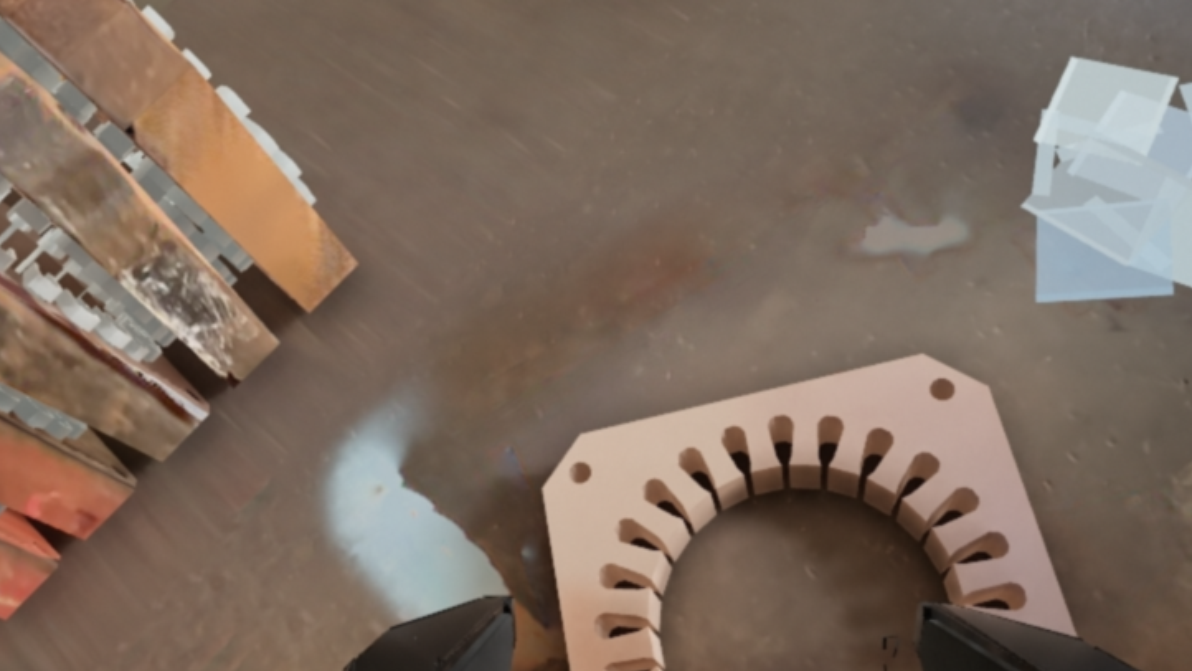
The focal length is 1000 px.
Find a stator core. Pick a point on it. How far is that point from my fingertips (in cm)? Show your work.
Where the fingertips would meet: at (712, 618), depth ≈ 10.5 cm
Stator core: at (121, 42), depth ≈ 24.7 cm
Ahead = object depth − fingertip depth = 24.7 − 10.5 = 14.2 cm
Right of the fingertips ≈ -12.8 cm
Down from the fingertips ≈ -11.6 cm
Distance = √(ahead² + right² + down²) = √(14.2² + (-12.8)² + (-11.6)²) = 22.4 cm
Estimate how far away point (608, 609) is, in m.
0.276
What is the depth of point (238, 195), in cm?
28.9
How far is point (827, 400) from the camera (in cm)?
28.4
